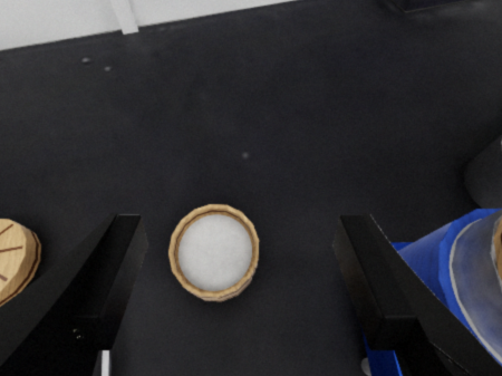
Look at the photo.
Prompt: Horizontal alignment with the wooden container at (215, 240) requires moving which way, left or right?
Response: left

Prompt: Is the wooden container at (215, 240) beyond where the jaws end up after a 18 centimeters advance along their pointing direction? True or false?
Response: false

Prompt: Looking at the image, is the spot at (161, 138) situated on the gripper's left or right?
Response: left

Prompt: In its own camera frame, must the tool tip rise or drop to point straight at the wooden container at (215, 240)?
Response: down

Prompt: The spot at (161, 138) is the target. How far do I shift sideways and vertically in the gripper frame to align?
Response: left: 9.3 centimeters, down: 6.2 centimeters

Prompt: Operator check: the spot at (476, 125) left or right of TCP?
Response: right

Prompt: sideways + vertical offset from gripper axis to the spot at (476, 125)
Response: right: 28.6 centimeters, down: 5.1 centimeters

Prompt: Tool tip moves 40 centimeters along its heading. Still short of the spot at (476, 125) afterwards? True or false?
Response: false

